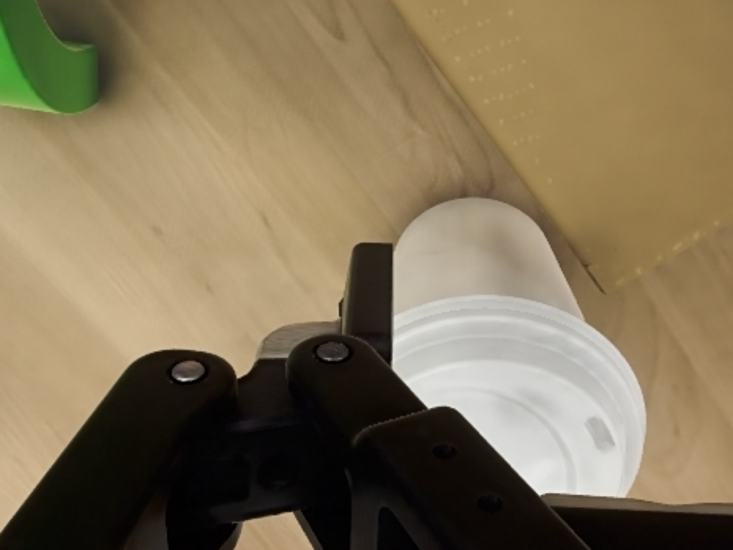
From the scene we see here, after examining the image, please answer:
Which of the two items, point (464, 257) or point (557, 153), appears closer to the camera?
point (557, 153)

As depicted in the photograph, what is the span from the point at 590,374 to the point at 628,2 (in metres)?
0.084

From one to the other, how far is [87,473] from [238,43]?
0.199m

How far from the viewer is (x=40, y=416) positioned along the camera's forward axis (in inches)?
13.86

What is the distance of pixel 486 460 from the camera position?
9.4 cm

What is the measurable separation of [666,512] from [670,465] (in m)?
0.262

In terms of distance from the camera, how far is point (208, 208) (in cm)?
30.3

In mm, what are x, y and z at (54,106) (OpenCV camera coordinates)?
(-85, -46, 252)

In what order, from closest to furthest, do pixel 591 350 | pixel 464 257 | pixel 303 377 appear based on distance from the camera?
1. pixel 303 377
2. pixel 591 350
3. pixel 464 257

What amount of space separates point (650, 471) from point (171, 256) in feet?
0.643

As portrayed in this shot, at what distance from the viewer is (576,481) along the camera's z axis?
0.217 metres

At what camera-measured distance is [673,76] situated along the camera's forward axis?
18.4 cm

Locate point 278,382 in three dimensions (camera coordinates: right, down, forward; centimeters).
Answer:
(-1.2, 1.5, 12.6)

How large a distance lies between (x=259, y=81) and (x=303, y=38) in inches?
0.77

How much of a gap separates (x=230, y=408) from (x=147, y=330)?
222 millimetres

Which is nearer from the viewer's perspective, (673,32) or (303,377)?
(303,377)

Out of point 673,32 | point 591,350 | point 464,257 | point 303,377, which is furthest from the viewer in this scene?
point 464,257

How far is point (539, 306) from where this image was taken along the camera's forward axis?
211 mm

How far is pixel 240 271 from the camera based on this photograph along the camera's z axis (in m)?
0.314

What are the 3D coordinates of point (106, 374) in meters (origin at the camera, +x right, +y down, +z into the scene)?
(-0.096, 0.037, 0.340)

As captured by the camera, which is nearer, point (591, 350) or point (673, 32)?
point (673, 32)

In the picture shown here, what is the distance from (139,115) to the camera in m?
0.289

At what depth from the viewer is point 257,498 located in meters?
0.121
